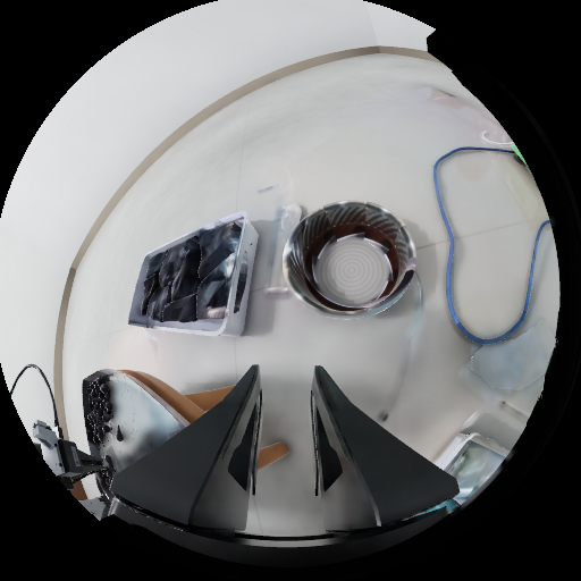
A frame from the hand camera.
(1) Depth of pixel 198,344 minus depth of the translucent sheet @ 502,372, in centimeters? Leave out the unit.
Solution: 20.0
(2) depth of the blue cable @ 448,229
Measure in centimeters. Leave out the unit.
Solution: 25.2
(3) How much deeper does pixel 363,76 sit in the image than the steel bowl @ 350,252, in centimeters? Leave out the unit.
Solution: 29.8
(4) Give me the depth of pixel 293,404. Measure in centimeters. Leave out the unit.
Solution: 26.1
(5) How long would a straight line from pixel 198,344 to the steel bowl @ 350,252 be, in centimeters? Leave out the unit.
Solution: 31.9
(6) Can you tell how far pixel 296,312 is from the camera, in centimeters? Leave out the unit.
Solution: 30.9
(7) Estimate depth: pixel 217,200. Measure in centimeters. Leave out the unit.
Solution: 50.7
(8) Range to pixel 152,228, in centimeters? Leave out the unit.
Solution: 63.1
